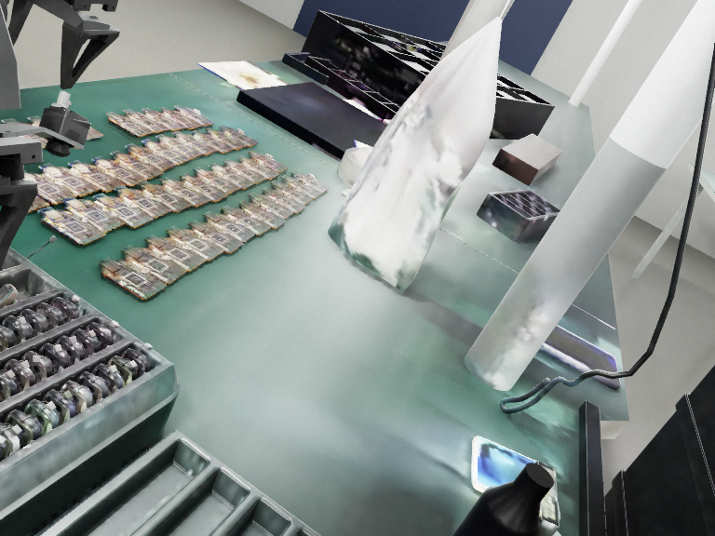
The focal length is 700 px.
For my depth test, please say which of the circuit board seen at (74, 225) and the white plastic bag seen at (399, 211) is the farther object.
=> white plastic bag
Give me the depth of the black flat box seen at (311, 116). Use millimetres.
=> 1339
Less than 1000 mm between the lens and pixel (677, 475)? True or false?
=> True.
